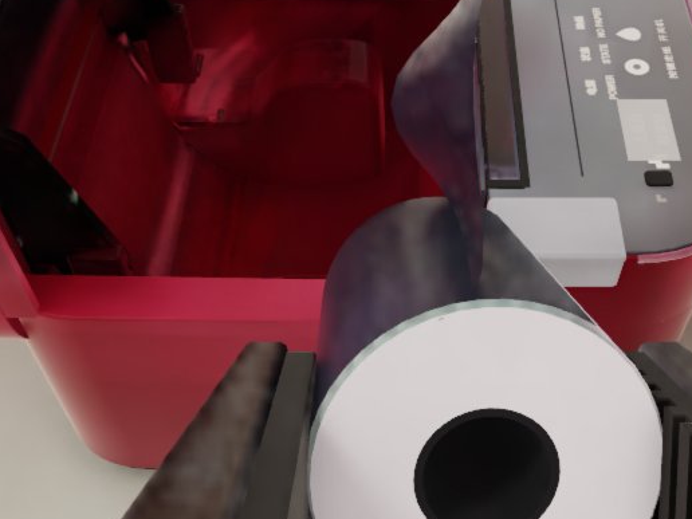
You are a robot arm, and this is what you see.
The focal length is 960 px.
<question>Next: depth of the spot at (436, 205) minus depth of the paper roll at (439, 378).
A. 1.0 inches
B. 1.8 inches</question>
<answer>B</answer>
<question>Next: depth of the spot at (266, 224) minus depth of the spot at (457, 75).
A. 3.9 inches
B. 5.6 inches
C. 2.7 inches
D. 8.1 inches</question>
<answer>D</answer>
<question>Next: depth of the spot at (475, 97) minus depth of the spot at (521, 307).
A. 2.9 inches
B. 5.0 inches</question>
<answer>B</answer>
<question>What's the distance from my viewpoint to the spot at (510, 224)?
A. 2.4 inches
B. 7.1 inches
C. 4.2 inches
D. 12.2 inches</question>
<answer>B</answer>
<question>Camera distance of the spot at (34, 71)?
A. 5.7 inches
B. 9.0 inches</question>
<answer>B</answer>
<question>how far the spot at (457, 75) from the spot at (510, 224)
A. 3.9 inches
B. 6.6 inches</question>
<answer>A</answer>
